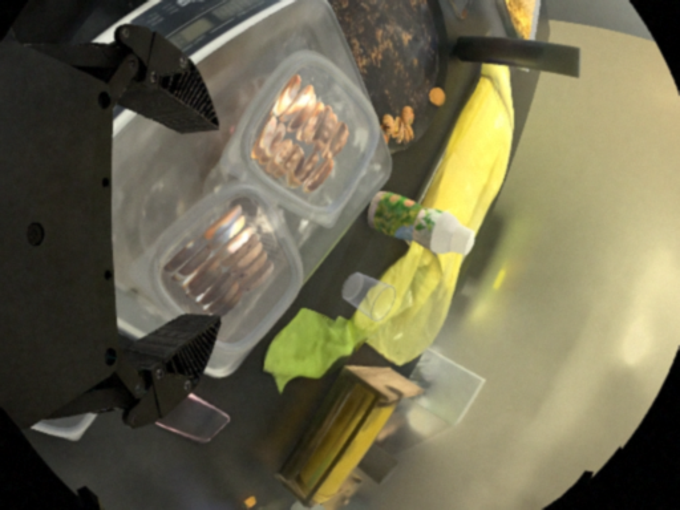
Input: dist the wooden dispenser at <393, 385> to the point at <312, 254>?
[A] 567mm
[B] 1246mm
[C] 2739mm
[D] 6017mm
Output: [A] 567mm
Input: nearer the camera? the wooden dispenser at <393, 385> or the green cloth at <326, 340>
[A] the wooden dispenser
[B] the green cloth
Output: [B] the green cloth
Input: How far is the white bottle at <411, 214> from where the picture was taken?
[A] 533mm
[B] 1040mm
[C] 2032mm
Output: [A] 533mm
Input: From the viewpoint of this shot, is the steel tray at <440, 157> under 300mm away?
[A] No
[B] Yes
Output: [A] No
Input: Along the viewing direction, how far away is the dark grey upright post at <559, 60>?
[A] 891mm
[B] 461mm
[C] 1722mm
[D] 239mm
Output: [B] 461mm
